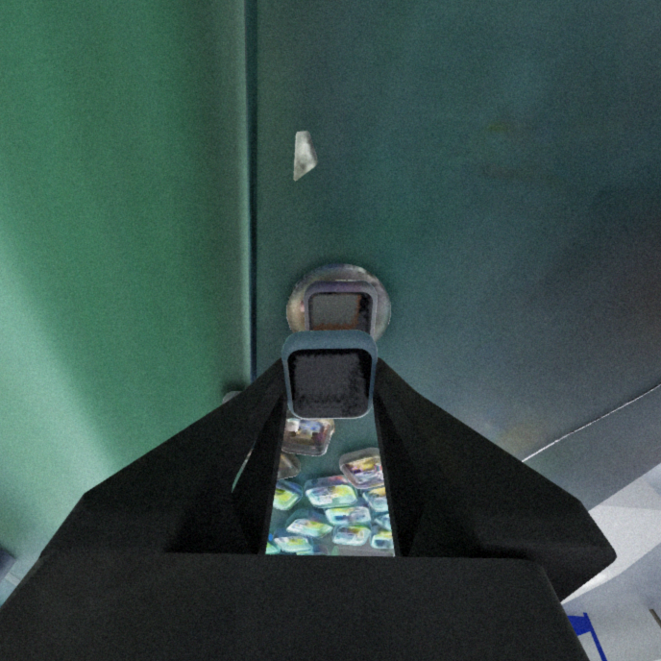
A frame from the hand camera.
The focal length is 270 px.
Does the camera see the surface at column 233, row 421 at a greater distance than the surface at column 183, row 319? No.
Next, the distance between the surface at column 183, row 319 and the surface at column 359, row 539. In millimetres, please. 298 mm.
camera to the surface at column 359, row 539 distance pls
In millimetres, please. 307 mm.
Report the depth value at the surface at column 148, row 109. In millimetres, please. 102 mm.
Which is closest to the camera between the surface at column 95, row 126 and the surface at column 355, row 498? The surface at column 95, row 126.
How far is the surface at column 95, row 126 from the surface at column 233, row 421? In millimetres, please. 134 mm.
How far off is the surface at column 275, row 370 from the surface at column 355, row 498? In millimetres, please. 208 mm.
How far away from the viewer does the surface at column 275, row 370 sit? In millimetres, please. 99 mm.
